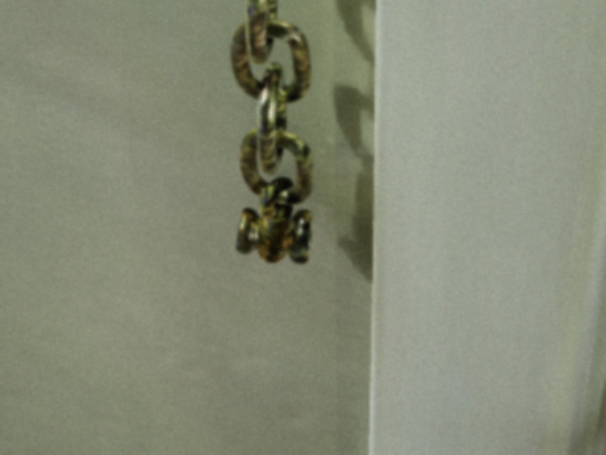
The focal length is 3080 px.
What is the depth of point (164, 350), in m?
0.682
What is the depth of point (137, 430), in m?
0.729
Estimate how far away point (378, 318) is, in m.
0.576
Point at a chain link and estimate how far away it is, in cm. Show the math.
Location: (284, 227)
Opposite edges: (230, 58), (311, 56)
Apparent size = √((311 − 230)² + (58 − 56)²) = 81 px
True size ≈ 1.4 cm
Depth = focal length × true size ÷ apparent size = 3080 × 1.4 ÷ 81 = 53.2 cm
